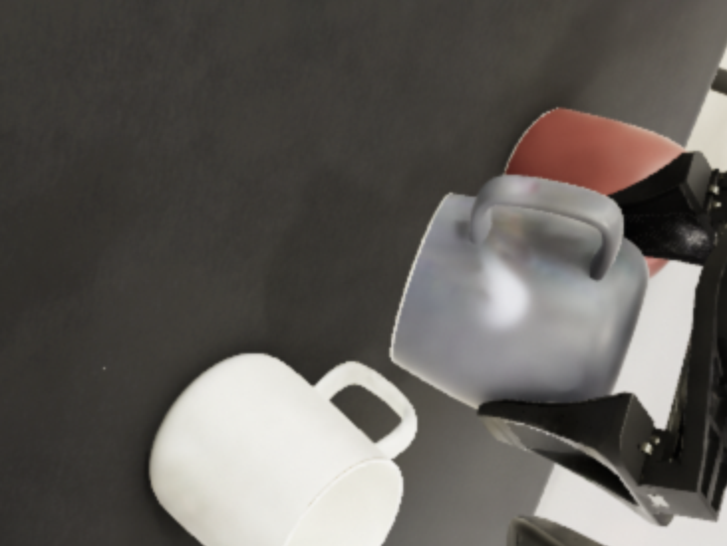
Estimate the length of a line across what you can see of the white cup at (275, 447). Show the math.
Actual size: about 12.2 cm
Edges: (193, 381), (386, 536)
Apparent size = sqrt((386 - 193)^2 + (536 - 381)^2) = 248 px
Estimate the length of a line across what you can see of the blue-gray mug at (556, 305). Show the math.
Actual size: about 8.8 cm
Edges: (413, 262), (635, 330)
Apparent size = sqrt((635 - 413)^2 + (330 - 262)^2) = 232 px
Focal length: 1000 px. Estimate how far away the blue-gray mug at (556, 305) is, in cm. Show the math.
Depth = focal length * actual size / apparent size = 1000 * 8.8 / 232 = 37.9 cm
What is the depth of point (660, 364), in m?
0.803
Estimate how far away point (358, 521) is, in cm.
49.8
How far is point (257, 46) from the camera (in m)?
0.429
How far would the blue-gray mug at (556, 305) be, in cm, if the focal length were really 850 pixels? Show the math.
Depth = focal length * actual size / apparent size = 850 * 8.8 / 232 = 32.2 cm
